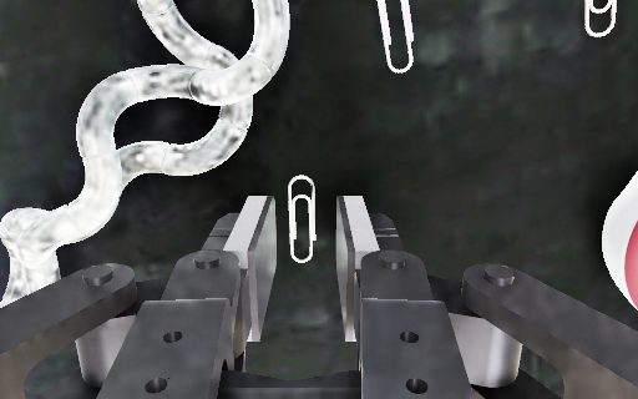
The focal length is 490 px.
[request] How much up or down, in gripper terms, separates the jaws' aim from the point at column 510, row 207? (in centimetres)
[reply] 0.3 cm up
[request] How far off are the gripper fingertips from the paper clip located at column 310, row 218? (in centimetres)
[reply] 1.5 cm
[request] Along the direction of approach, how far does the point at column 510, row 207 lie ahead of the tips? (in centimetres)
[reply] 1.6 cm
